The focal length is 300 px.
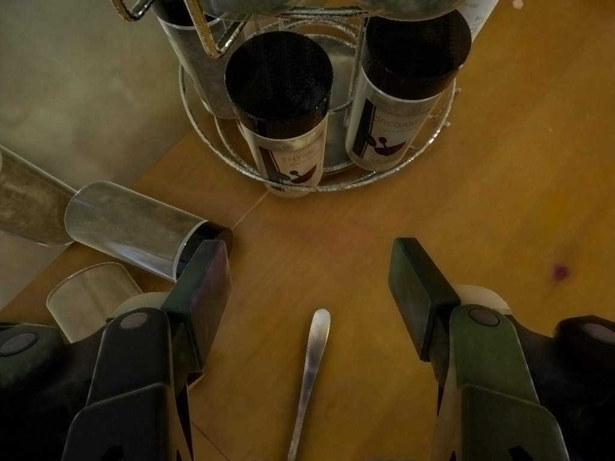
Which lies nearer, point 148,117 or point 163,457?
point 163,457

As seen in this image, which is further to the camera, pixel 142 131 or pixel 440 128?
pixel 142 131

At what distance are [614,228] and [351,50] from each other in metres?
0.233

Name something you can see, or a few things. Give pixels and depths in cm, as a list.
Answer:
- fork [318, 347]: 19.0 cm
- spice jar [375, 143]: 17.1 cm

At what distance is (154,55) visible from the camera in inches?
8.27

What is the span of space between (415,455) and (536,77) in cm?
29.5

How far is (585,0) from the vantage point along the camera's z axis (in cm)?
26.2

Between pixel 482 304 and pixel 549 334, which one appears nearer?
pixel 482 304

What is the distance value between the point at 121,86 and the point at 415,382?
28.0 cm

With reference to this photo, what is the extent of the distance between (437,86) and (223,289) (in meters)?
0.118

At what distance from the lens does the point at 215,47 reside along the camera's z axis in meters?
0.076

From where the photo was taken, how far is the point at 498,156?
0.743ft

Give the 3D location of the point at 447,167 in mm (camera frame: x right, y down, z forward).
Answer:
(105, -48, 225)

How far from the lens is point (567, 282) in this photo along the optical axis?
204 mm

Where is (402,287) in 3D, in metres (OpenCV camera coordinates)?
(0.030, 0.018, 0.094)

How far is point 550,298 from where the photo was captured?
20.2cm

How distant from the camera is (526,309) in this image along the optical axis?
200 mm

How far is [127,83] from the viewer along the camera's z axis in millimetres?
208
